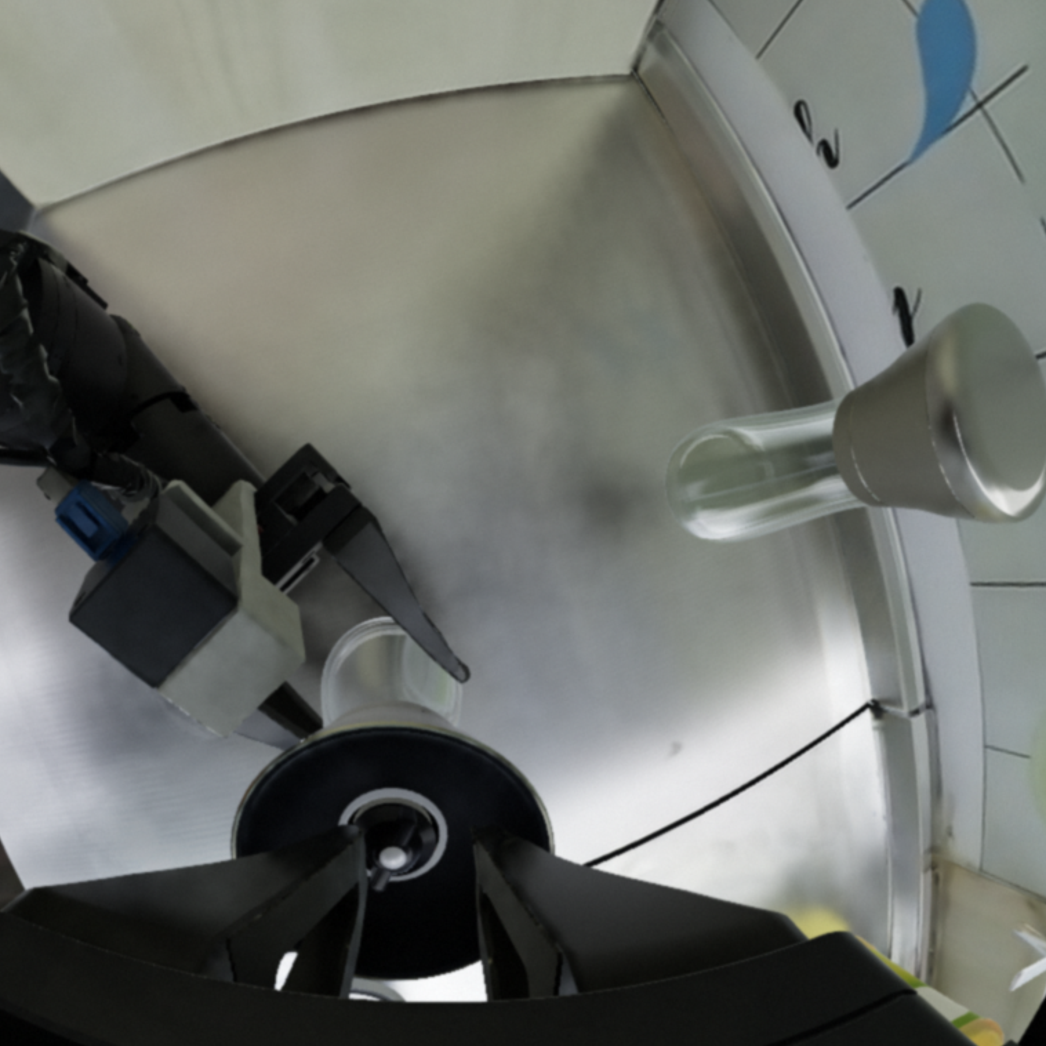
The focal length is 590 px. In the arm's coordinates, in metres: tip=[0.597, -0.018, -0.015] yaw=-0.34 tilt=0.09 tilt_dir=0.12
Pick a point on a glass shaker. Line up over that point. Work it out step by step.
Glass shaker: at (780, 460)
Spot straight below the gripper: (419, 832)
Error right in the picture ≈ 0.140 m
Error up in the picture ≈ 0.089 m
Picture right, in the arm's axes = (cos(yaw), sin(yaw)) = (cos(-0.34), sin(-0.34)) = (0.943, -0.333)
Picture up, in the arm's axes = (-sin(yaw), cos(yaw)) = (0.333, 0.943)
Move = error right × picture right + error up × picture up = 0.140 × (0.943, -0.333) + 0.089 × (0.333, 0.943) = (0.162, 0.037) m
Goal = tip + move = (0.597, -0.018) + (0.162, 0.037) = (0.759, 0.019) m
Length of the move = √(0.162² + 0.037²) = 0.166 m
Lined up before moving (within 0.02 m)? 0.166 ≥ 0.02, so no
